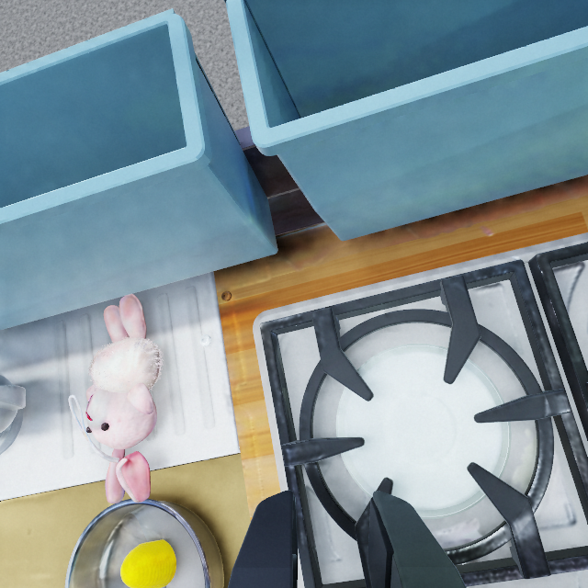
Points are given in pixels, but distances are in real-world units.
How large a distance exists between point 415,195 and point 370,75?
4.5cm

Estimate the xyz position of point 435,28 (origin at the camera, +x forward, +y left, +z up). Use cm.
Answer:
(16.3, -4.5, 8.5)

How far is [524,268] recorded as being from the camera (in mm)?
241

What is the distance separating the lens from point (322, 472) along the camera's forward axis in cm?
25.3

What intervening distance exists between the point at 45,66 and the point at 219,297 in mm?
169

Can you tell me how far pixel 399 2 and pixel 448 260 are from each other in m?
0.151

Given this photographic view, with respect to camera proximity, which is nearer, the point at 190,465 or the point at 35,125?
the point at 35,125

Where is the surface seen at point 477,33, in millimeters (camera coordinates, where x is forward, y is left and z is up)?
(169, -61, 86)

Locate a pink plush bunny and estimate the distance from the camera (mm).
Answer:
(130,377), 272 mm

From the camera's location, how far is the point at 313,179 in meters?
0.155

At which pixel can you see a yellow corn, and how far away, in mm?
(143,568), 332 mm

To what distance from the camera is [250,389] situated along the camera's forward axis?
284 mm

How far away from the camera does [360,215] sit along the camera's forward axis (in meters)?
0.200

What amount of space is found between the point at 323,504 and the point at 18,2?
136.5cm

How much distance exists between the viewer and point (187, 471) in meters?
0.377

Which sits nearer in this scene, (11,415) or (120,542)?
(11,415)

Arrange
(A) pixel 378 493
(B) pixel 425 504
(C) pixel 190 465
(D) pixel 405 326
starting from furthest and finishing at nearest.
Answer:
(C) pixel 190 465, (D) pixel 405 326, (B) pixel 425 504, (A) pixel 378 493

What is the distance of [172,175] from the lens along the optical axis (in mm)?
135

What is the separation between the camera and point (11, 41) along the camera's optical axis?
1.143 m
